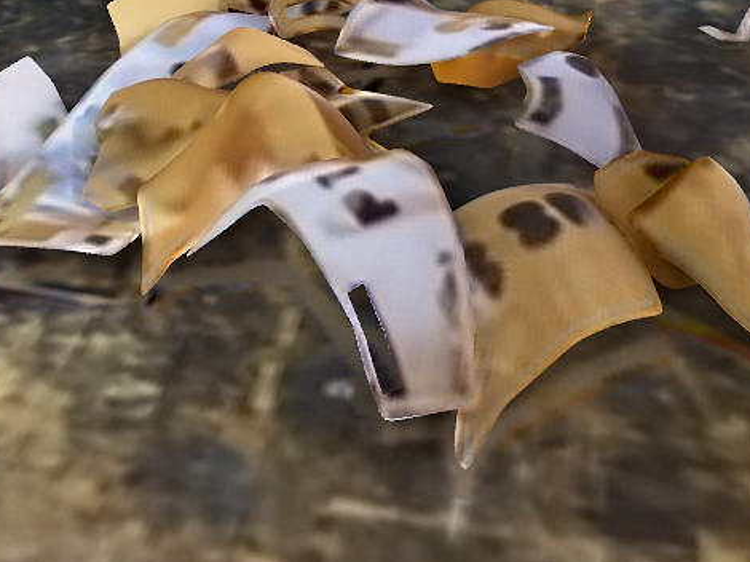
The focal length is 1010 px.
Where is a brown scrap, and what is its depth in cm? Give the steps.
Pixel: (264, 120)
Opposite edges: (140, 220), (330, 102)
Size in the image = sqrt((330 - 140)^2 + (220 - 102)^2) = 224 px
Actual size: about 3.7 cm
Distance = focal length * actual size / size in the image = 1010 * 3.7 / 224 = 16.7 cm
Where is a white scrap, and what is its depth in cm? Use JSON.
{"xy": [560, 98], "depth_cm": 17.3}
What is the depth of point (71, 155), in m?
0.179
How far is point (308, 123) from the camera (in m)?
0.162
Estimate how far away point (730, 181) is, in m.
0.143
